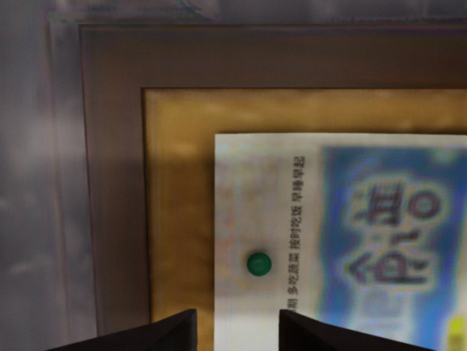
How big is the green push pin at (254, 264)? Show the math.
Real size ≈ 1.1 cm
Opposite edges: (246, 264), (271, 264)
Apparent size = 271 - 246 = 25 px
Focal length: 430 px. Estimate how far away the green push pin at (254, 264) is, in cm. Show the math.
Distance = focal length · real size / apparent size = 430 · 1.1 / 25 = 18.9 cm
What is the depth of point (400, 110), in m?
0.184
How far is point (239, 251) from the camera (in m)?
0.194
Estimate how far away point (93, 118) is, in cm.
18.1
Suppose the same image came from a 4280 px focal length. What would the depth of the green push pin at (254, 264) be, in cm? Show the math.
Distance = focal length · real size / apparent size = 4280 · 1.1 / 25 = 188.3 cm
